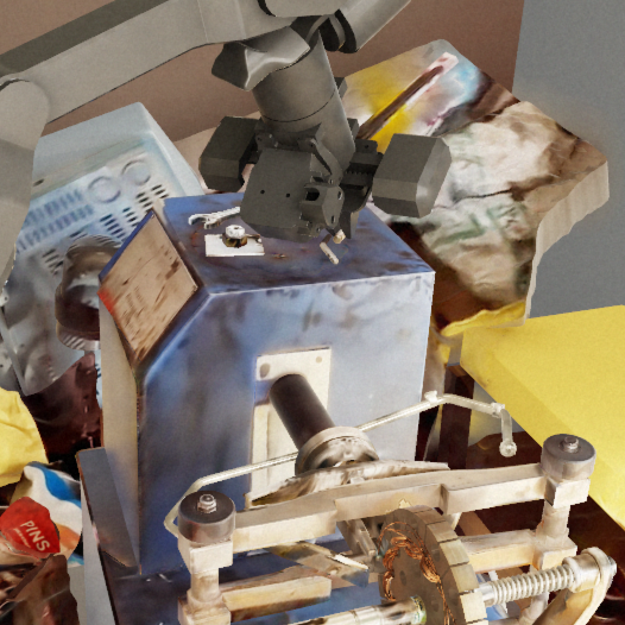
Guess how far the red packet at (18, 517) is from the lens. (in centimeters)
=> 124 centimeters from the camera.
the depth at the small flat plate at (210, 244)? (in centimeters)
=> The camera is 90 centimeters from the small flat plate at (210, 244).
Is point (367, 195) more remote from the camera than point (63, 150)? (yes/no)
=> no
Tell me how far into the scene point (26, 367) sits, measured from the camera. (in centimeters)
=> About 182 centimeters.
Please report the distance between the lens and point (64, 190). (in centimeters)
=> The camera is 166 centimeters from point (64, 190).
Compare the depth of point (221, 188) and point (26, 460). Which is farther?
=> That's point (26, 460).
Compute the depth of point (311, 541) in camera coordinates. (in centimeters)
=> Point (311, 541) sits about 97 centimeters away.
